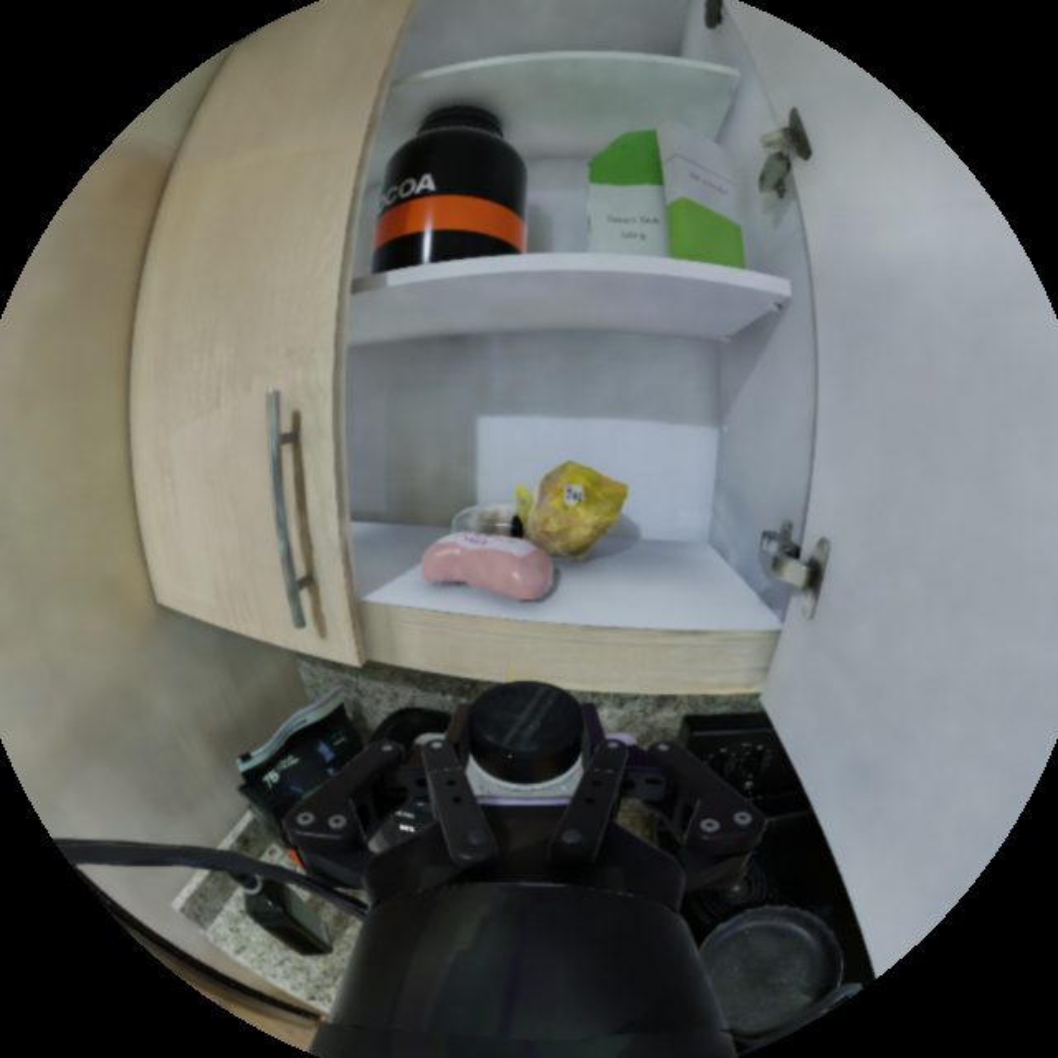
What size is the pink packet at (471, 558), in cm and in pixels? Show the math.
Real size: about 12.1 cm
Edge pixels: (428, 549), (551, 576)
Size in pixels = sqrt((551 - 428)^2 + (576 - 549)^2) = 126 px
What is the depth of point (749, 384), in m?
0.382
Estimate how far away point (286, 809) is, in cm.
47.6
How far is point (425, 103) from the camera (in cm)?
27.9
